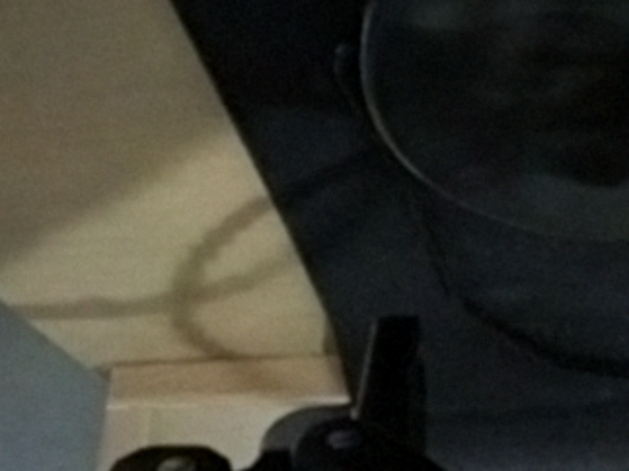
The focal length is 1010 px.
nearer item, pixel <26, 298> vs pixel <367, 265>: pixel <367, 265>
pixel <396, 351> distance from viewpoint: 143mm
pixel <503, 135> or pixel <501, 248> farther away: pixel <501, 248>
